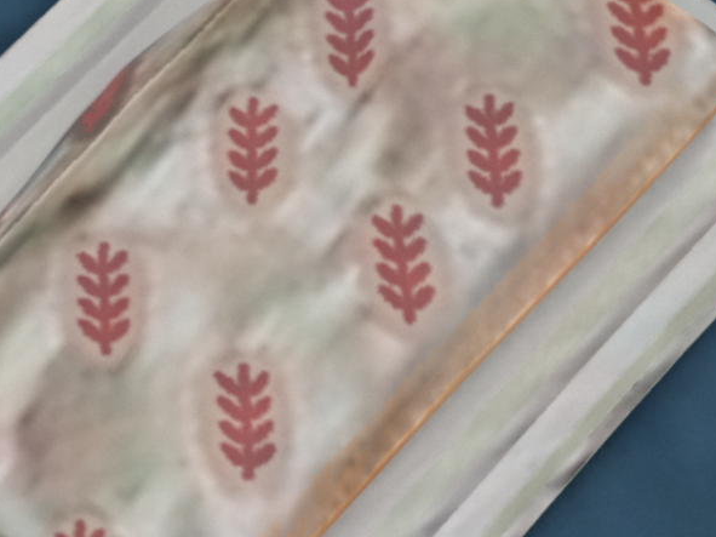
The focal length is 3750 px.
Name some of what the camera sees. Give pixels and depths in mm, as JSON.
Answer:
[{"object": "beige food package", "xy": [150, 292], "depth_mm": 597}]

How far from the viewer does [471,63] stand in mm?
623

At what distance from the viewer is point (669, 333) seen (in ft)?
2.037

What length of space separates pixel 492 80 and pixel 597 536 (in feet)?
0.255

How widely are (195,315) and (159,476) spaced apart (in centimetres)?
2.8

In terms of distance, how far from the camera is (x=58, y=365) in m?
0.589

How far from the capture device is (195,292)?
597mm

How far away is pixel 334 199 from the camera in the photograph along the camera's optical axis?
60.9 cm

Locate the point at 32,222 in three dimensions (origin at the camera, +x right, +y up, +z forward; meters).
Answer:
(-0.052, 0.007, 0.604)

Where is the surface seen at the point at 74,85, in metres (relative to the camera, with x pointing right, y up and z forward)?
(-0.049, 0.031, 0.644)

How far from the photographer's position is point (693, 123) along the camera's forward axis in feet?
2.071

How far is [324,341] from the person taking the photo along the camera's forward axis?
59.7cm

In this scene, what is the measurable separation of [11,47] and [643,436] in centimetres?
13.0

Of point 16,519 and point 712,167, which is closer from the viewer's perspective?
point 16,519

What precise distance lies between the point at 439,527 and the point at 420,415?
0.019 metres

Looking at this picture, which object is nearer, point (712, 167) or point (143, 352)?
point (143, 352)

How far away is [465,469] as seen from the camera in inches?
23.98
